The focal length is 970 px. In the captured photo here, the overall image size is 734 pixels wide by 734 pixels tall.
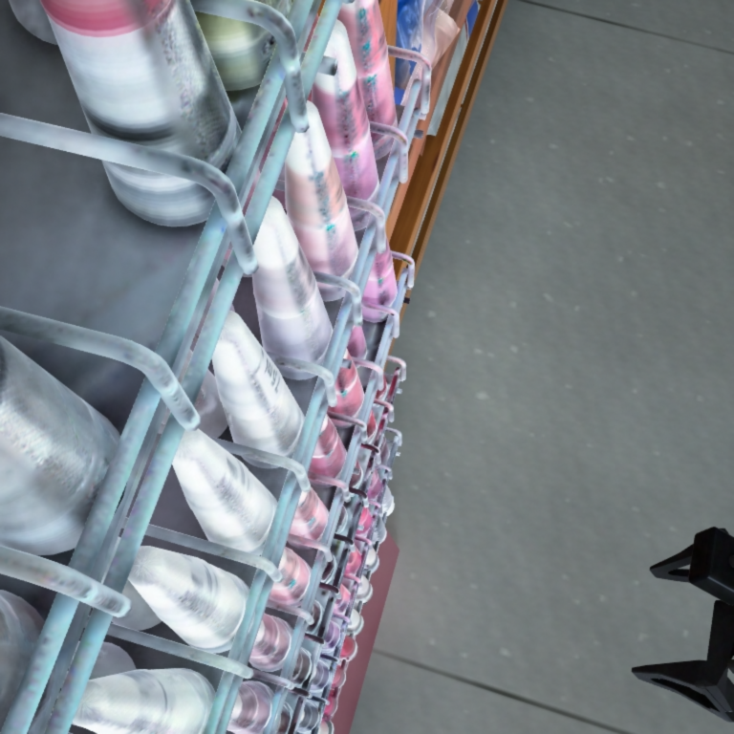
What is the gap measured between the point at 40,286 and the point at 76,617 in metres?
0.06

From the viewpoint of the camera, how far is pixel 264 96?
15.2 centimetres

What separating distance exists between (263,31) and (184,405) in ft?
0.21

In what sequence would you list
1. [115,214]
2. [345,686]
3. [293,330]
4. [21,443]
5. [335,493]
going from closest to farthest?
[21,443], [115,214], [293,330], [335,493], [345,686]

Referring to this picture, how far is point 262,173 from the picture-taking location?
167 millimetres

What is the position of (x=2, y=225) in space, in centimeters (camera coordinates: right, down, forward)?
(-6.2, -2.4, 16.5)

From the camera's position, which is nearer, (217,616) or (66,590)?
(66,590)

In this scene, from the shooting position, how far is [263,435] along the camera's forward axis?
10.82 inches

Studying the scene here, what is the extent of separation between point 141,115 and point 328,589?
0.45 metres

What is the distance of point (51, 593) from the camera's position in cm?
14.3

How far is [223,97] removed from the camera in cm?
14.8

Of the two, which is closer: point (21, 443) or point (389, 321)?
point (21, 443)

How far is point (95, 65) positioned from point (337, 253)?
0.563 feet

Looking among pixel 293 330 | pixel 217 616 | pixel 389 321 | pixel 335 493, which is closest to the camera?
pixel 217 616

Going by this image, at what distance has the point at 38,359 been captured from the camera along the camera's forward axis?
0.512 feet

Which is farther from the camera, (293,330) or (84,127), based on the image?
(293,330)

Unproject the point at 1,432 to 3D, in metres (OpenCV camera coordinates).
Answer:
(-0.041, 0.007, 0.108)

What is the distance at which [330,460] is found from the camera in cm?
42.3

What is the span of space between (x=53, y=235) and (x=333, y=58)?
6.0 cm

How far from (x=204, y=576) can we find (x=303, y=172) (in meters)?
0.11

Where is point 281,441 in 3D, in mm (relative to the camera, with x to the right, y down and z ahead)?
(-25, 22, 284)

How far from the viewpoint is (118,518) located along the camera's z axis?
14.6 centimetres

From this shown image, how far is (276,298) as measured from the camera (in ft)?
0.86
